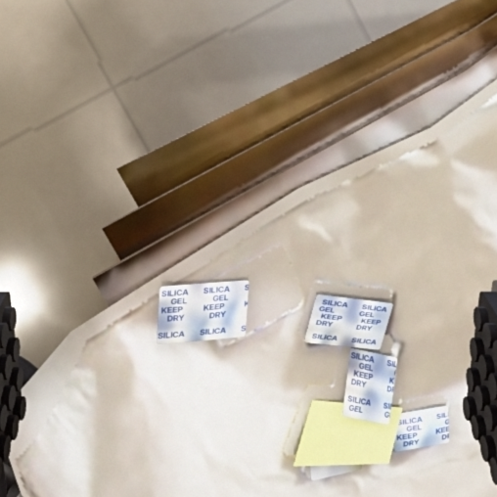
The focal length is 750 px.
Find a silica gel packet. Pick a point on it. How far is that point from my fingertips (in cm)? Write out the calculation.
Where the fingertips would meet: at (243, 334), depth ≈ 10.9 cm
Silica gel packet: at (187, 312), depth ≈ 36.2 cm
Forward = object depth - fingertip depth = 36.2 - 10.9 = 25.3 cm
Right of the fingertips ≈ -2.3 cm
Down from the fingertips ≈ 5.4 cm
Distance = √(forward² + right² + down²) = √(25.3² + (-2.3)² + 5.4²) = 26.0 cm
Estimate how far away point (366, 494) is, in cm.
38.9
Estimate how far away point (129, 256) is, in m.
0.37
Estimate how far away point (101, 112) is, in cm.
86.7
